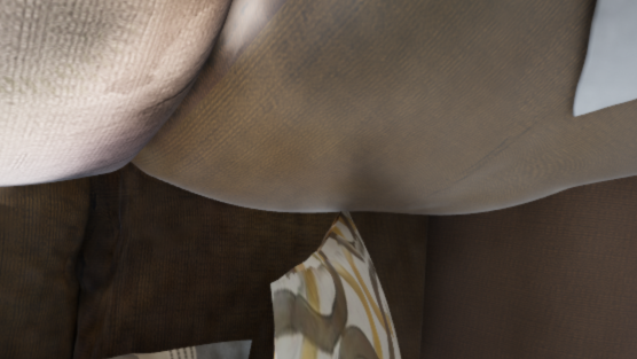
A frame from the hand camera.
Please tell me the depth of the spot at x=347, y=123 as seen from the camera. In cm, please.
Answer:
approximately 37.0 cm
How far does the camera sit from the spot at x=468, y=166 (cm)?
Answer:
approximately 47.0 cm
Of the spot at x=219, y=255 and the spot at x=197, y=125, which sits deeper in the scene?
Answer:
the spot at x=219, y=255
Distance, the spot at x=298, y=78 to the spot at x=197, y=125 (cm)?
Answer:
approximately 9.8 cm
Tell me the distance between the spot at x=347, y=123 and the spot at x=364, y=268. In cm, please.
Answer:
approximately 15.9 cm
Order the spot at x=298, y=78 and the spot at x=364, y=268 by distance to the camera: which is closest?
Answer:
the spot at x=298, y=78
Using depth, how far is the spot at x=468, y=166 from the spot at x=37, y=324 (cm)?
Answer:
approximately 44.3 cm
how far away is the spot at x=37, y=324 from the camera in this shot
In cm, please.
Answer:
approximately 46.9 cm
